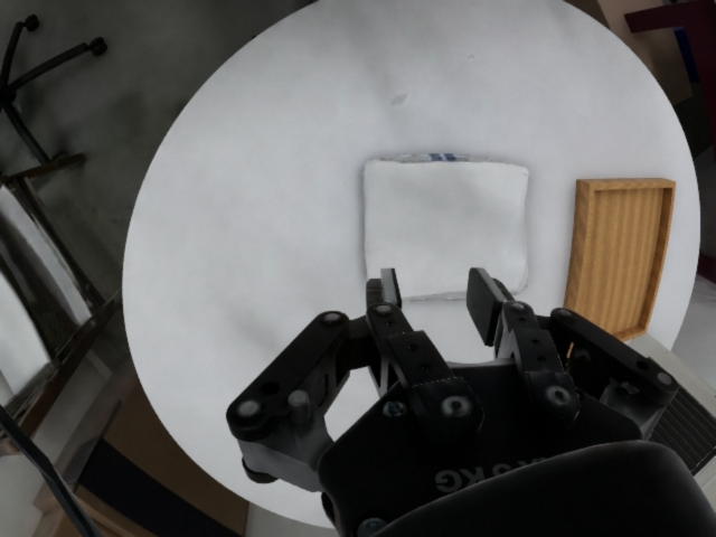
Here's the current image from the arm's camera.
depth offset the office chair seen at (38,151) relative to the point at (274,140): 472 mm
the point at (563,207) distance from viewpoint: 350 mm
depth to the point at (138,370): 373 mm
foreground pick, the point at (126,246) vs the wooden tray seen at (648,312): The point at (126,246)
larger camera distance the point at (272,57) or the point at (509,256): The point at (509,256)
